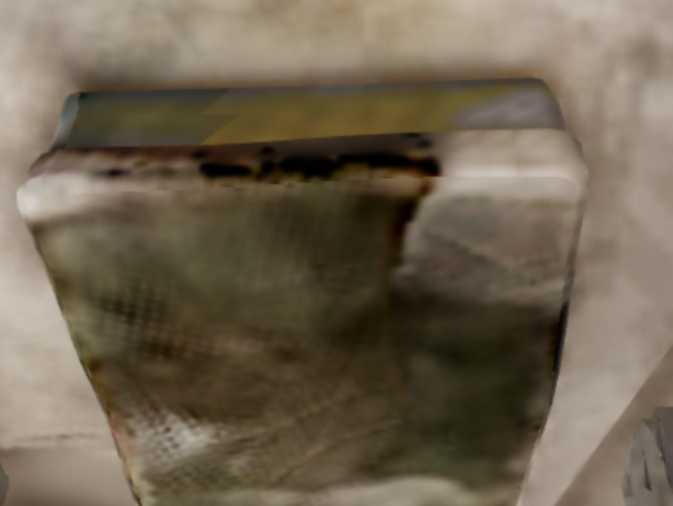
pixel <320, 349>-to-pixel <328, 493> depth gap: 0.027 meters.
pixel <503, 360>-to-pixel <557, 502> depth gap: 0.070 meters.
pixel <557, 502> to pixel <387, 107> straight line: 0.118 meters.
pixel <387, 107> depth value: 0.101 meters.
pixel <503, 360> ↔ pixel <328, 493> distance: 0.043 meters.
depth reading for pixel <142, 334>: 0.109 meters.
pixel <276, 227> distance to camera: 0.096 meters.
